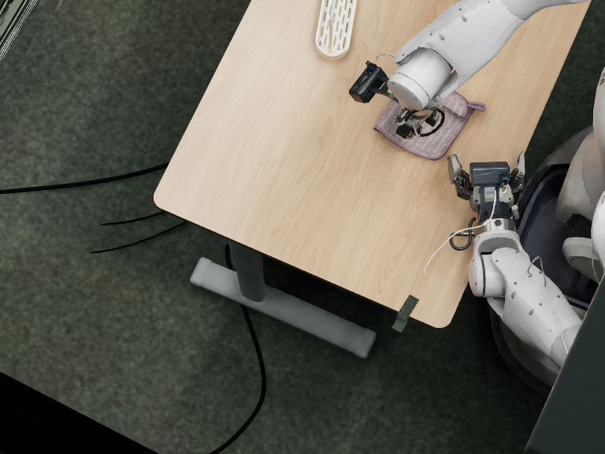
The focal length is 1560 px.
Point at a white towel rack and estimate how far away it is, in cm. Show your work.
Location: (328, 30)
Endpoints: (317, 26), (352, 31)
Apparent size = sqrt((352 - 317)^2 + (31 - 26)^2) = 35 px
Actual size: about 6.7 cm
Depth = focal length * actual size / apparent size = 1560 * 6.7 / 35 = 298.6 cm
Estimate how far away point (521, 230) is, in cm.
324.6
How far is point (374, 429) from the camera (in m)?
3.409
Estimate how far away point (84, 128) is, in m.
3.628
